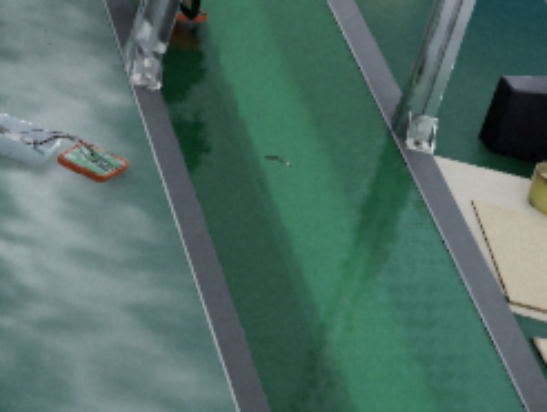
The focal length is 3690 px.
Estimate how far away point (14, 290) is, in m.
3.75
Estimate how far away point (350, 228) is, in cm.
424.2
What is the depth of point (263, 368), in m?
3.78
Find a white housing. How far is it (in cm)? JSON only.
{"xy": [32, 154], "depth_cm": 407.9}
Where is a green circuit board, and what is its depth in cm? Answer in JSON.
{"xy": [90, 170], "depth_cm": 411.0}
